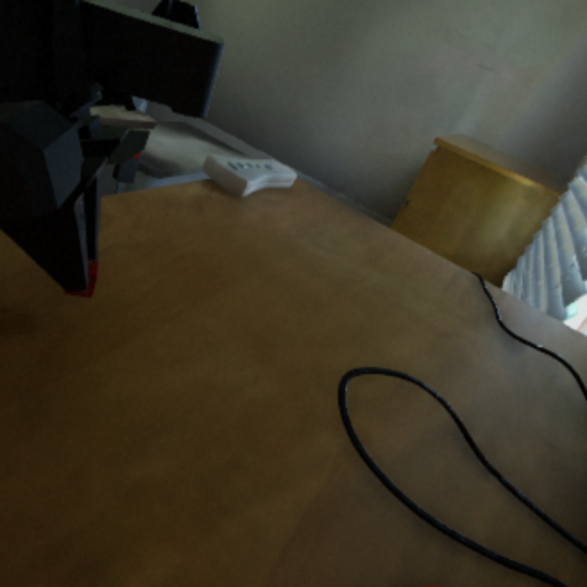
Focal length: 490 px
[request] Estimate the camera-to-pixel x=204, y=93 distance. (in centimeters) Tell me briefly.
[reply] The camera is 18.9 centimetres from pixel x=204, y=93.
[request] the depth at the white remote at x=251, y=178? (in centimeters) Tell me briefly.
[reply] It's 50.6 centimetres away.
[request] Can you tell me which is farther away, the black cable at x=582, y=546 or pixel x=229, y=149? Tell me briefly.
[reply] I'd go with pixel x=229, y=149.
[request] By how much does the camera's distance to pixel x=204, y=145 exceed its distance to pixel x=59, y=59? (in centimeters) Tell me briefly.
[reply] 181.5 centimetres.
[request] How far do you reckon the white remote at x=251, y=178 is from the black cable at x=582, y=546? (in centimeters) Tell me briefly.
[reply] 39.1 centimetres or so.
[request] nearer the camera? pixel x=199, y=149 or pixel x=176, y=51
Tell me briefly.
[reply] Pixel x=176, y=51 is closer.
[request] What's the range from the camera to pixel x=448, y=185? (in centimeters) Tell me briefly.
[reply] Somewhere near 172.8 centimetres.
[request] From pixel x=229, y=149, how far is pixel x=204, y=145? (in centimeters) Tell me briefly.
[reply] I'd say 13.4 centimetres.
